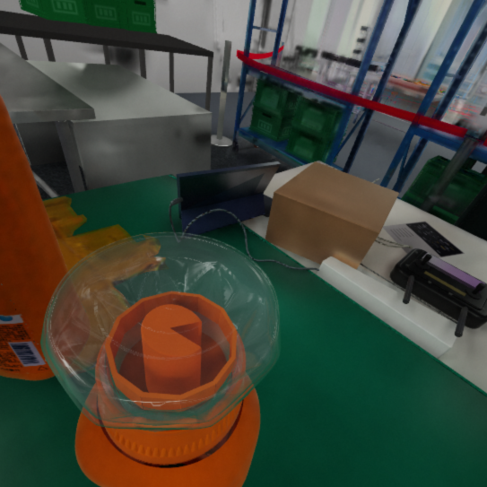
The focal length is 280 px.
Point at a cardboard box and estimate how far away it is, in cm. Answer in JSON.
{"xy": [327, 225], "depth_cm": 54.8}
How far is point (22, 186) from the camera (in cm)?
16.7
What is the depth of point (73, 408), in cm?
32.5
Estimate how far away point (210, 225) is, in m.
0.61
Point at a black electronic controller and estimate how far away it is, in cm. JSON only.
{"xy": [465, 289], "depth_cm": 58.2}
